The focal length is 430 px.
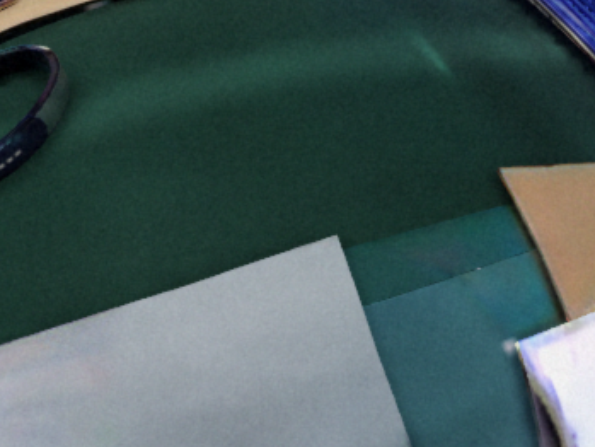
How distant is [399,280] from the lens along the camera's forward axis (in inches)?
9.87

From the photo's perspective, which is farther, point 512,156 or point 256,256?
point 512,156

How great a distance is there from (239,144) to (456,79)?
0.713ft

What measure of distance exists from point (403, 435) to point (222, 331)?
0.112 metres

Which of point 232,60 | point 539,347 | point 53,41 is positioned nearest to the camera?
point 539,347

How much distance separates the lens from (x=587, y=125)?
1.203 ft

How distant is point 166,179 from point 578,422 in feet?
1.022

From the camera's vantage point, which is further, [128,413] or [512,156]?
[512,156]

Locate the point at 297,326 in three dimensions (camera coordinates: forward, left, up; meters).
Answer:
(0.228, 0.000, -0.056)

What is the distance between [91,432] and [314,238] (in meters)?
0.176

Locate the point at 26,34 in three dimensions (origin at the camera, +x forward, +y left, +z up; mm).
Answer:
(422, 322, 244)

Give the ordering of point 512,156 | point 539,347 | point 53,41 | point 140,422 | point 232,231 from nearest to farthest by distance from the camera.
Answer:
point 140,422 → point 539,347 → point 232,231 → point 512,156 → point 53,41

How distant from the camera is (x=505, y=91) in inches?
14.86

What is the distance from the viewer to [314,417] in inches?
7.93

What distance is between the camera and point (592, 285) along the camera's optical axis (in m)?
0.251

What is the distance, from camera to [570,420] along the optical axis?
0.195 m

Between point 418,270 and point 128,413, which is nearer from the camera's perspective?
point 128,413

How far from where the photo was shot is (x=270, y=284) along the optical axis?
0.791 feet

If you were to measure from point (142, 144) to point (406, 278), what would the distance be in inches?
8.52

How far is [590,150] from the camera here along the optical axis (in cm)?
34.5

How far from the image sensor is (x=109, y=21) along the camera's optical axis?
42.3cm

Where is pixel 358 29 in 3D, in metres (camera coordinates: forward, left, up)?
(0.413, -0.062, 0.201)

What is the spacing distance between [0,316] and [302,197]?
0.723 feet
